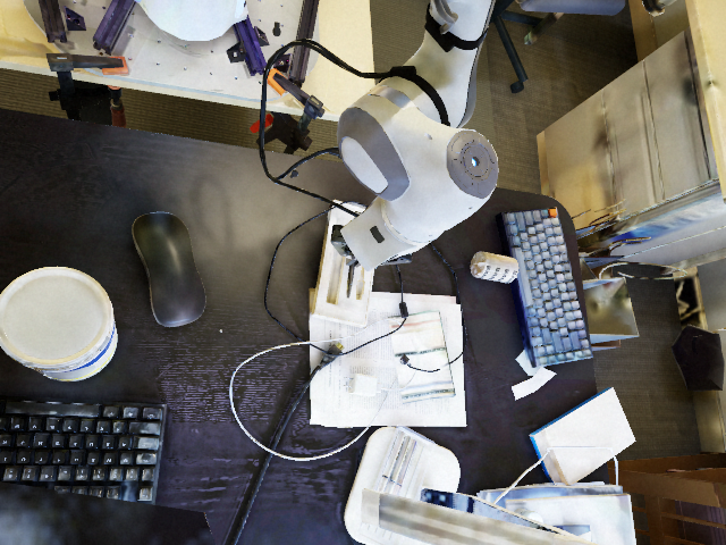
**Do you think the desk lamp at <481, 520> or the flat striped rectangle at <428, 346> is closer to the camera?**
Of the desk lamp at <481, 520> and the flat striped rectangle at <428, 346>, the shallower in depth is the desk lamp.

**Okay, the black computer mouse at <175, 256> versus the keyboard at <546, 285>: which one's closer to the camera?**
In this photo, of the black computer mouse at <175, 256> and the keyboard at <546, 285>, the one closer to the camera is the black computer mouse.

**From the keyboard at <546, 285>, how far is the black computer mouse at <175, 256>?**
The keyboard at <546, 285> and the black computer mouse at <175, 256> sit about 67.7 cm from each other.

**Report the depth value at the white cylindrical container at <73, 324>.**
From the lens, the white cylindrical container at <73, 324> is about 54.6 cm away.

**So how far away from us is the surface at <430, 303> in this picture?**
The photo places the surface at <430, 303> at a depth of 95.6 cm.

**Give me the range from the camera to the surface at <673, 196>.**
Looking through the camera, the surface at <673, 196> is about 158.2 cm away.

